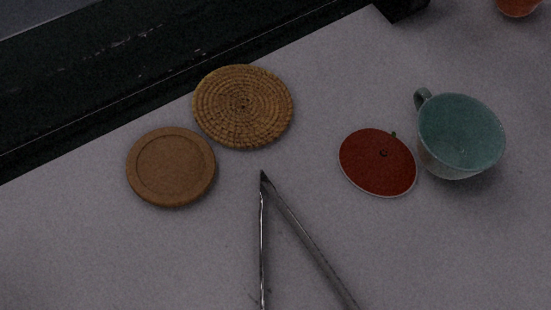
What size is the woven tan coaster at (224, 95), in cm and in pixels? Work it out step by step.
True size ≈ 11.0 cm
Edge pixels: (192, 106), (293, 106)
Size in pixels = 293 − 192 = 101 px
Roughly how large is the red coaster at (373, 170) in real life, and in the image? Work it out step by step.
True size ≈ 9.0 cm
Edge pixels: (348, 133), (408, 192)
Size in pixels = √((408 − 348)² + (192 − 133)²) = 84 px
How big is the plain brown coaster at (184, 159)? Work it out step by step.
True size ≈ 9.0 cm
Edge pixels: (125, 167), (216, 167)
Size in pixels = 216 − 125 = 91 px
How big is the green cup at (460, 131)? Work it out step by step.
True size ≈ 9.3 cm
Edge pixels: (415, 134), (503, 129)
Size in pixels = √((503 − 415)² + (134 − 129)²) = 88 px
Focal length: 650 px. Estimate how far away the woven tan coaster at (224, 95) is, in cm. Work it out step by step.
Distance from the camera = focal length × true size ÷ size in pixels = 650 × 11.0 ÷ 101 = 70.8 cm
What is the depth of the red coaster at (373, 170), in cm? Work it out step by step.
Distance from the camera = focal length × true size ÷ size in pixels = 650 × 9.0 ÷ 84 = 69.6 cm
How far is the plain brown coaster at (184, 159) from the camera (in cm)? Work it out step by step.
Distance from the camera = focal length × true size ÷ size in pixels = 650 × 9.0 ÷ 91 = 64.3 cm
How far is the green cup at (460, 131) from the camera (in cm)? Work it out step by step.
Distance from the camera = focal length × true size ÷ size in pixels = 650 × 9.3 ÷ 88 = 68.7 cm
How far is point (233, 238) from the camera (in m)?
0.631
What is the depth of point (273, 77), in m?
0.722
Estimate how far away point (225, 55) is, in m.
0.750
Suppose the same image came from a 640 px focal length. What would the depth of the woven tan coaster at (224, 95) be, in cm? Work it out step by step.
Distance from the camera = focal length × true size ÷ size in pixels = 640 × 11.0 ÷ 101 = 69.7 cm
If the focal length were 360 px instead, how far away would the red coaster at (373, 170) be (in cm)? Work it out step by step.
Distance from the camera = focal length × true size ÷ size in pixels = 360 × 9.0 ÷ 84 = 38.6 cm
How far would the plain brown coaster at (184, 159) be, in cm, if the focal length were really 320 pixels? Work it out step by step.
Distance from the camera = focal length × true size ÷ size in pixels = 320 × 9.0 ÷ 91 = 31.6 cm
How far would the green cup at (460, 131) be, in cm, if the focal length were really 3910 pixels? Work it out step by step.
Distance from the camera = focal length × true size ÷ size in pixels = 3910 × 9.3 ÷ 88 = 413.2 cm
